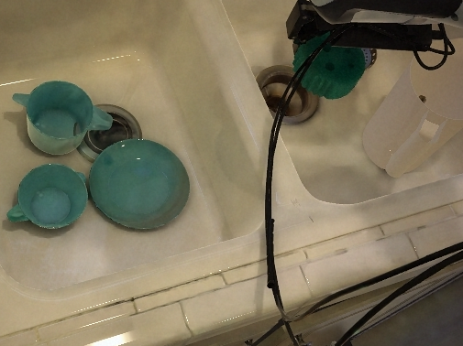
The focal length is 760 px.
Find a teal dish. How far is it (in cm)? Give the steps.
Position in the image: (159, 188)
Edges: (88, 183), (189, 183)
Size in pixels = 189 - 88 = 101 px
Actual size ≈ 15.1 cm
Depth = focal length · actual size / size in pixels = 760 · 15.1 / 101 = 113.6 cm
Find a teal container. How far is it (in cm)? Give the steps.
Position in the image: (57, 191)
Edges: (18, 189), (86, 202)
Size in pixels = √((86 - 18)² + (202 - 189)²) = 69 px
Actual size ≈ 9.7 cm
Depth = focal length · actual size / size in pixels = 760 · 9.7 / 69 = 106.8 cm
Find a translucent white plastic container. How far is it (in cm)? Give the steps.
Position in the image: (406, 117)
Edges: (400, 76), (451, 136)
Size in pixels = √((451 - 400)² + (136 - 76)²) = 79 px
Actual size ≈ 11.5 cm
Depth = focal length · actual size / size in pixels = 760 · 11.5 / 79 = 110.6 cm
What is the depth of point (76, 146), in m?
1.136
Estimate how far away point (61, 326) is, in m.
0.836
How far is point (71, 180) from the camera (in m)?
1.100
